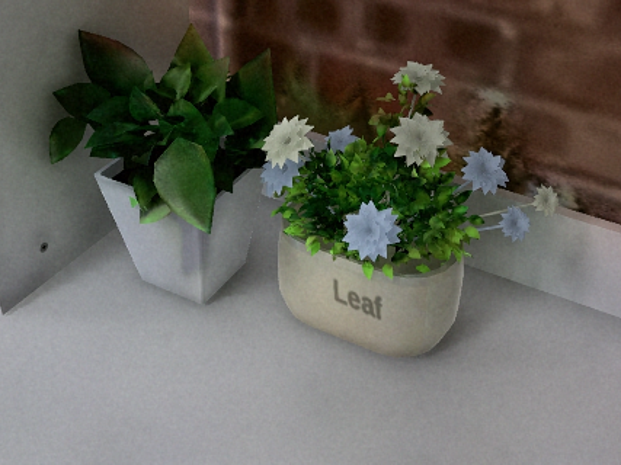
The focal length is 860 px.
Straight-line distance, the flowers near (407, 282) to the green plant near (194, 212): 6 inches.
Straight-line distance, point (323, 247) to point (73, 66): 9 inches.
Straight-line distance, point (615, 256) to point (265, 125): 11 inches.
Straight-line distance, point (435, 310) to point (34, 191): 12 inches.
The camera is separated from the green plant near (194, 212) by 21 inches.
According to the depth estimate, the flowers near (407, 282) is 23 inches from the camera.
